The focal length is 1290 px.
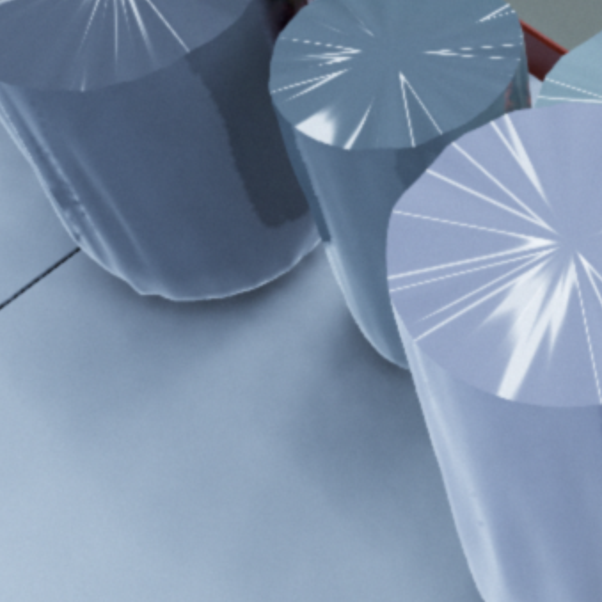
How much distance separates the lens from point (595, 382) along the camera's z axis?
0.294m

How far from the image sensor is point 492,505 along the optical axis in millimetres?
356

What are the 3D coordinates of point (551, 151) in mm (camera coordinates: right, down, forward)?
(65, -39, 336)

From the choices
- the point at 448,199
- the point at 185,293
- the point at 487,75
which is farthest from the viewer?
the point at 185,293

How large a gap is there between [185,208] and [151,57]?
80mm

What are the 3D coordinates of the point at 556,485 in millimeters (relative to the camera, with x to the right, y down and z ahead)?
(65, 47, 330)

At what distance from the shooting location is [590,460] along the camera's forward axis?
12.35 inches

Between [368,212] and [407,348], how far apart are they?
5.74 inches

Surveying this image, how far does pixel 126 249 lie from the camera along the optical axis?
23.00 inches

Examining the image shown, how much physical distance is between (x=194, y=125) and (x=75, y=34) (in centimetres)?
5.9

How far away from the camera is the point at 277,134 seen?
549 mm

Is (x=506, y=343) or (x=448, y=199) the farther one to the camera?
(x=448, y=199)

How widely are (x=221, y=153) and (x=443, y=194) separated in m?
0.213

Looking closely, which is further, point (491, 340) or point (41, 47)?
point (41, 47)

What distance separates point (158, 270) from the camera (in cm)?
59.1

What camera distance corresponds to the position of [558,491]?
1.092 ft

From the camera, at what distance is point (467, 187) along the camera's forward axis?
1.102 ft
